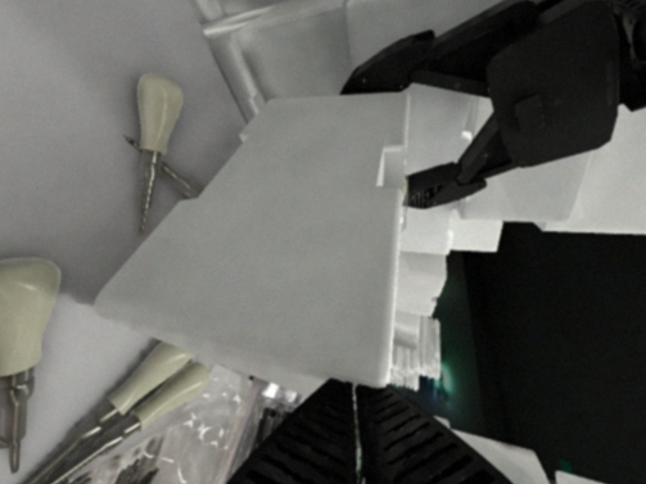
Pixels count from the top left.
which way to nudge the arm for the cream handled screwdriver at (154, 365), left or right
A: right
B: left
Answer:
B
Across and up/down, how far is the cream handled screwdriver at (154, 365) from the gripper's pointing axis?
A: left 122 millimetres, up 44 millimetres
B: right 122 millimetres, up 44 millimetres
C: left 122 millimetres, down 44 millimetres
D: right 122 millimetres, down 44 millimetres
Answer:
C
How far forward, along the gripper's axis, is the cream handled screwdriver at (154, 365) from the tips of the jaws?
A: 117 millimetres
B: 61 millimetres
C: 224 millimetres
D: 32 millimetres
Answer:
B
